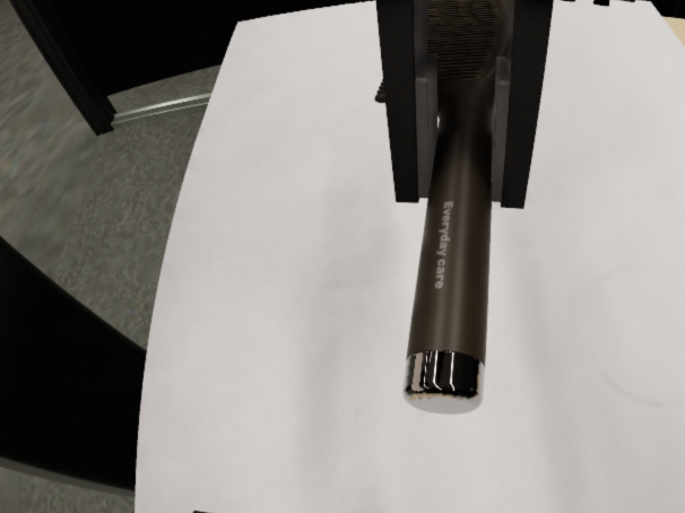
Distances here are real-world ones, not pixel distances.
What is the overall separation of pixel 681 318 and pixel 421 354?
0.242 meters

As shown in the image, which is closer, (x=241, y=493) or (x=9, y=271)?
(x=241, y=493)

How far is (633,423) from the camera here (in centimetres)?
22.2

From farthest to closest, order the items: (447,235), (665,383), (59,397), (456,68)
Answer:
(59,397) → (665,383) → (456,68) → (447,235)

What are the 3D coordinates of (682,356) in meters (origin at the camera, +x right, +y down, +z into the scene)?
(0.204, 0.060, 0.233)

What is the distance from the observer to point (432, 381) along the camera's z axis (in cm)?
9.7

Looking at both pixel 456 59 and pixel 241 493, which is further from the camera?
pixel 241 493

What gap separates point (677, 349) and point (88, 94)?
5.603 ft

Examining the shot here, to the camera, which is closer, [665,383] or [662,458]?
[662,458]

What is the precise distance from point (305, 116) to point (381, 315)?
200 millimetres

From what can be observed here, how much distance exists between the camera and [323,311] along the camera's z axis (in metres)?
0.302

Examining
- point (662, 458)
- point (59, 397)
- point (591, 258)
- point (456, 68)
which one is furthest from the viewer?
point (59, 397)

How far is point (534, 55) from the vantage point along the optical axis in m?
0.101

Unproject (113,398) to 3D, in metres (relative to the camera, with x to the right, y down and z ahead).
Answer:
(-0.240, 0.138, 0.441)

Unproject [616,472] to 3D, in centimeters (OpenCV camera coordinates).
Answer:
(14.5, 11.9, 21.0)

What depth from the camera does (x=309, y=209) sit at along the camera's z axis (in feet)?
1.139

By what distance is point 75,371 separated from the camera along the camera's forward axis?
0.392 m

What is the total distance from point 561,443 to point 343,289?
163mm

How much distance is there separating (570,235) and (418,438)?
167 millimetres

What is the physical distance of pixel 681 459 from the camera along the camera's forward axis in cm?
20.3

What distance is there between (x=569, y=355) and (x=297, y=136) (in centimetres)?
27.0

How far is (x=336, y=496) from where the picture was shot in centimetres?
24.0

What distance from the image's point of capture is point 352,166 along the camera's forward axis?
36.1cm
